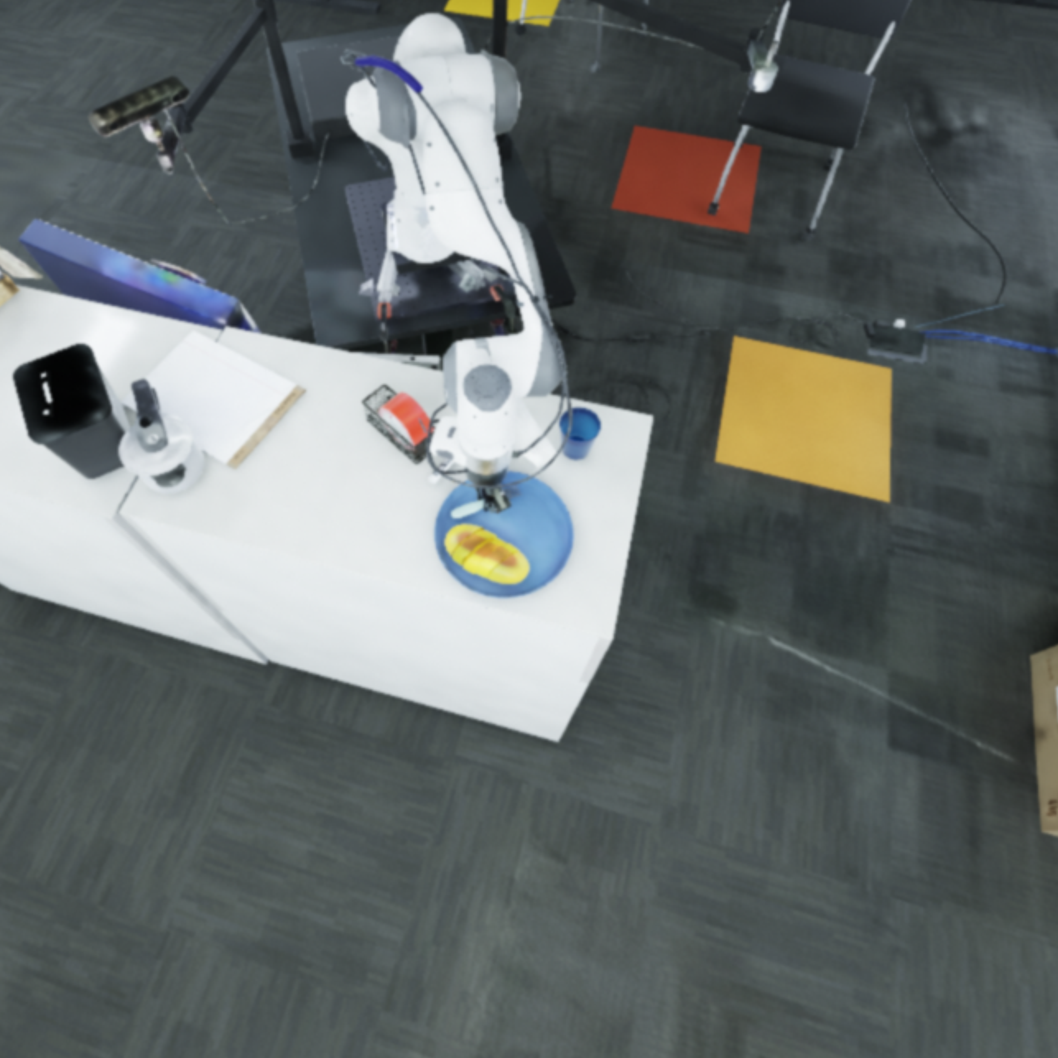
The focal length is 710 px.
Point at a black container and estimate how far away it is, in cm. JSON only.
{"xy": [61, 384], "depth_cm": 125.6}
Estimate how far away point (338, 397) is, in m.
1.432
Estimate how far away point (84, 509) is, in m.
1.316
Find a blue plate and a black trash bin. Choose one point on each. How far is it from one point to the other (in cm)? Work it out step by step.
Blue plate: at (553, 535), depth ≈ 127.1 cm
Black trash bin: at (81, 446), depth ≈ 126.0 cm
Offset across the image ≈ 85.3 cm
Depth offset = 127.1 - 126.0 = 1.1 cm
Straight-line distance = √(offset across the image² + depth offset²) = √(85.3² + 1.1²) = 85.3 cm
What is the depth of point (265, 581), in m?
1.446
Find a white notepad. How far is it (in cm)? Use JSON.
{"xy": [208, 390], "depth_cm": 143.7}
